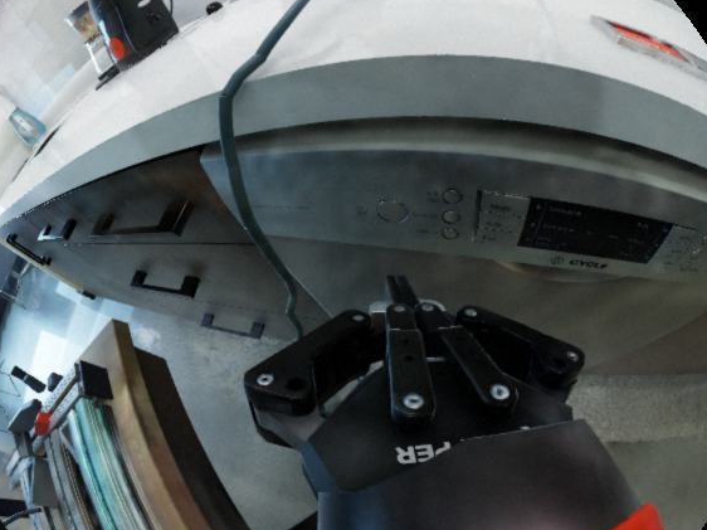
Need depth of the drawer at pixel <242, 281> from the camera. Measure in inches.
20.0 inches.
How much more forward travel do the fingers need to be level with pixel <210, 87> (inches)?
1.8 inches.
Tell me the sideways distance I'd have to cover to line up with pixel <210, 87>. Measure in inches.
Left: 4.6 inches.
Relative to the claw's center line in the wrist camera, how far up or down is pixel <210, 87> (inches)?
Up: 5.0 inches.
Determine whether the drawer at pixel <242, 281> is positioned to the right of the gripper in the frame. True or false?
False.
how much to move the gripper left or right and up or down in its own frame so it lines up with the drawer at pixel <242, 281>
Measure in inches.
Left: 7.7 inches, down: 5.1 inches.
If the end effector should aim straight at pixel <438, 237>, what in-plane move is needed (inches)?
Right: 1.6 inches, up: 0.8 inches.
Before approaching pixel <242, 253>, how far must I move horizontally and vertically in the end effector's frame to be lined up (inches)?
Left: 6.3 inches, down: 2.1 inches.
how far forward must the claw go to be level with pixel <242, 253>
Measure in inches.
8.9 inches.
